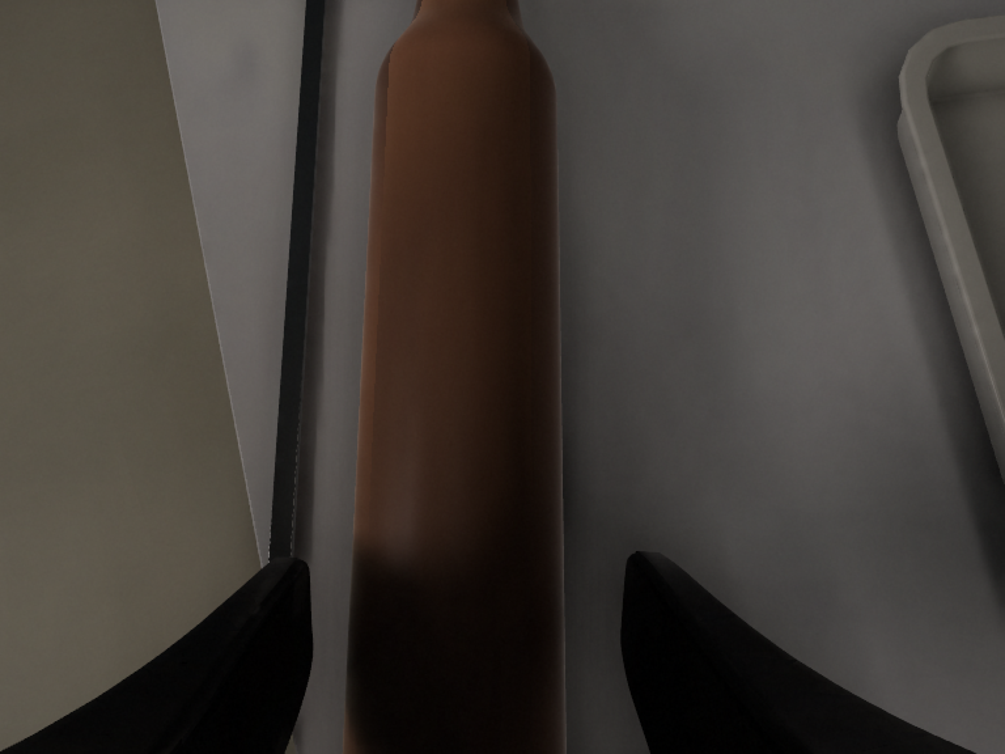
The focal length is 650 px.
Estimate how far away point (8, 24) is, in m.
0.187
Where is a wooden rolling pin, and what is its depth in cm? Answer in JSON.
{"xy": [437, 215], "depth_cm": 11.9}
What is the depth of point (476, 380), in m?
0.113
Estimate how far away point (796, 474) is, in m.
0.152
